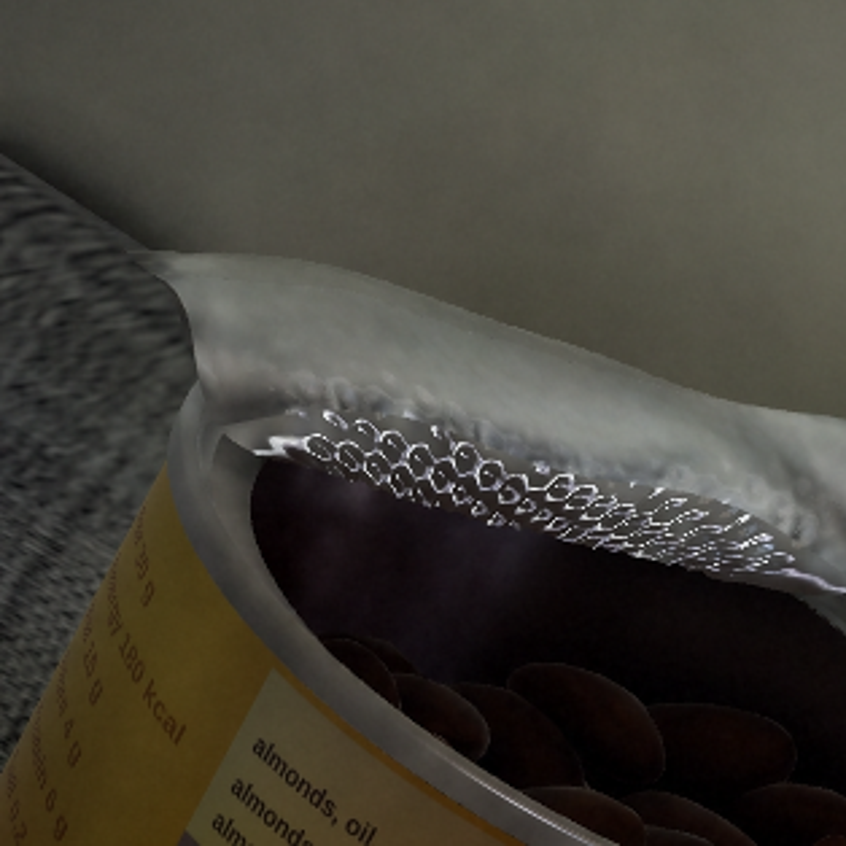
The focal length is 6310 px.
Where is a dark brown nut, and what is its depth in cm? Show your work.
Position in the image: (626, 742)
Edge pixels: (540, 663), (660, 777)
Apparent size = sqrt((660 - 540)**2 + (777 - 663)**2) = 166 px
Actual size ~ 1.5 cm
Depth = focal length * actual size / apparent size = 6310 * 1.5 / 166 = 57.0 cm
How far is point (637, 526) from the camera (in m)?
0.55
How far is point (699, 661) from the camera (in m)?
0.57
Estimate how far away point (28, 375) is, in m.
0.65
